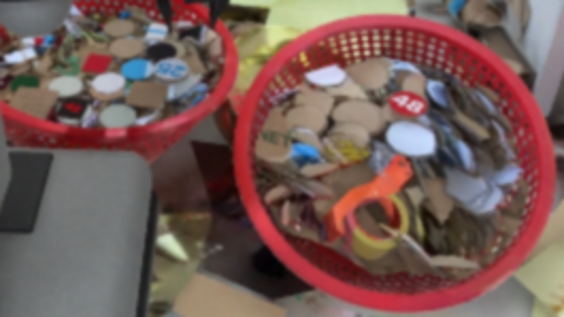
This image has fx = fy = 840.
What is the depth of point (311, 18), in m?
1.611
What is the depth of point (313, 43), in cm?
127.8
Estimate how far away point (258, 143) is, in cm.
121.9
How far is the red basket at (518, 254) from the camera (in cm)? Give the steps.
Real span: about 44.6 cm
Edges: (234, 163), (555, 163)
Span in pixels = 555 - 234 = 321 px
Depth = focal length * real span / span in pixels = 840 * 44.6 / 321 = 116.7 cm
